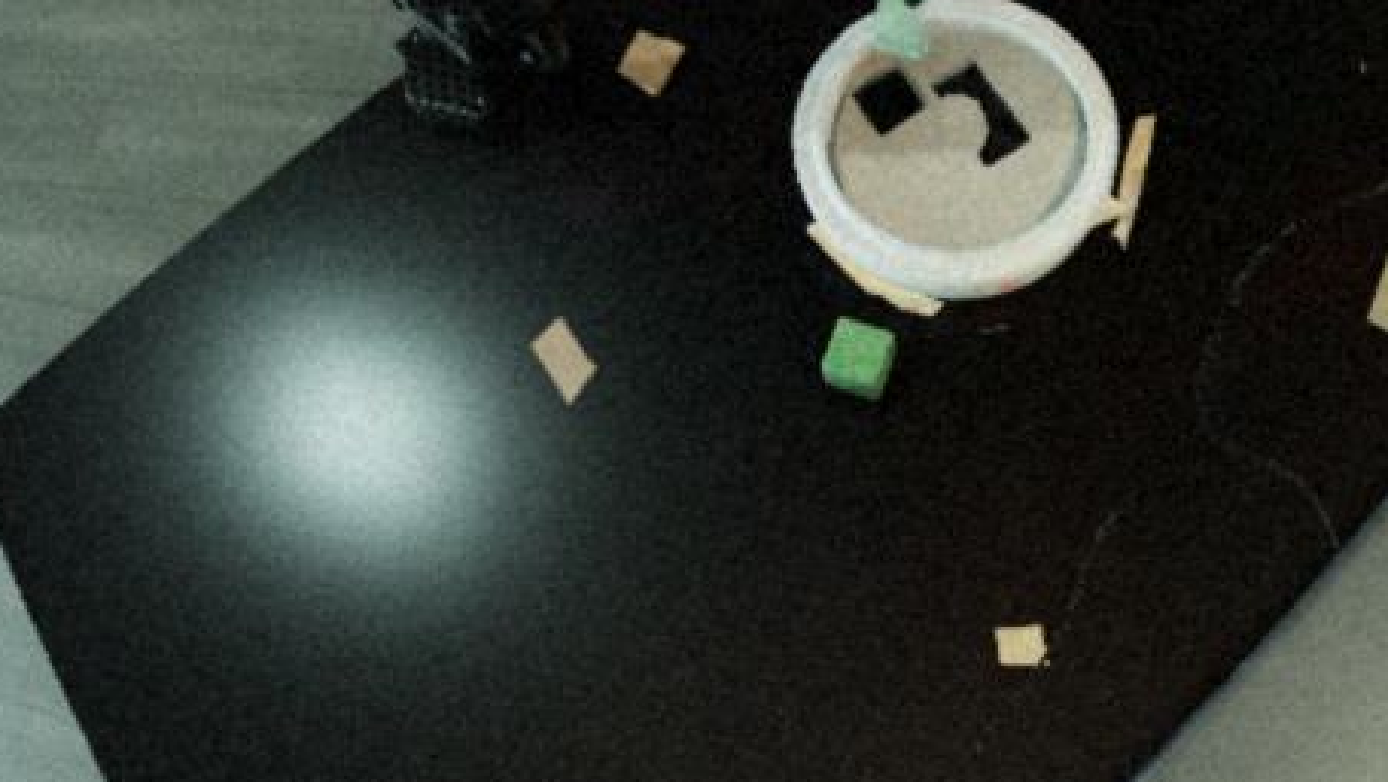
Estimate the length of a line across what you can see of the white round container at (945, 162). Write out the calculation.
Actual span: about 17.5 cm
Edges: (794, 146), (1120, 146)
Span in the image = 1120 - 794 = 326 px
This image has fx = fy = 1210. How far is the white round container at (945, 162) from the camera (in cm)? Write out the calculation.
Depth = focal length * actual span / span in the image = 1210 * 17.5 / 326 = 65.0 cm
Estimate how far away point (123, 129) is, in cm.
167.3
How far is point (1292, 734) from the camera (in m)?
0.515
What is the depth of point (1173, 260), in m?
0.636
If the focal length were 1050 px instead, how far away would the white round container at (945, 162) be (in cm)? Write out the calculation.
Depth = focal length * actual span / span in the image = 1050 * 17.5 / 326 = 56.4 cm
